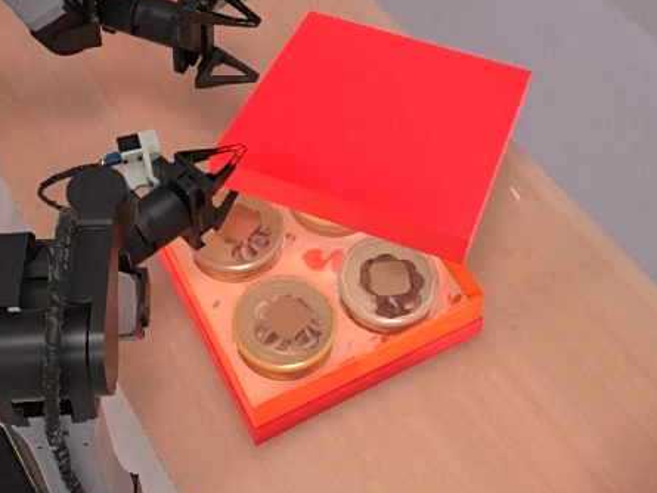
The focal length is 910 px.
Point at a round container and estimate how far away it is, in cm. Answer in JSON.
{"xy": [288, 325], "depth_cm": 97.1}
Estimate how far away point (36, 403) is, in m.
0.642
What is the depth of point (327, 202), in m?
0.965
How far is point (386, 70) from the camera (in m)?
1.102
